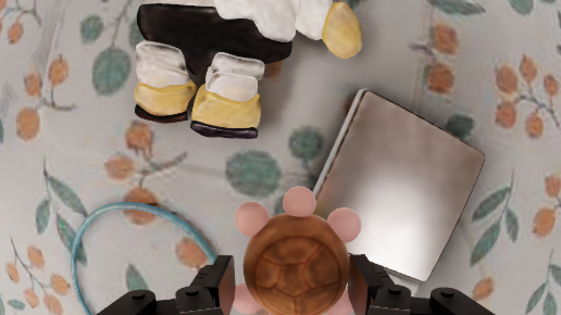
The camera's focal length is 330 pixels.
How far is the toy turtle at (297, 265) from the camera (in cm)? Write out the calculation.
Actual size ≈ 4.7 cm
Endpoints: (242, 265), (350, 266)
Size in the image = √((350 - 242)² + (266 - 265)²) = 108 px
Depth = focal length · actual size / size in the image = 330 · 4.7 / 108 = 14.4 cm
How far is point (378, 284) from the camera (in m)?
0.116
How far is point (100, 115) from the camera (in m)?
0.208
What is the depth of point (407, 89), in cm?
20.9
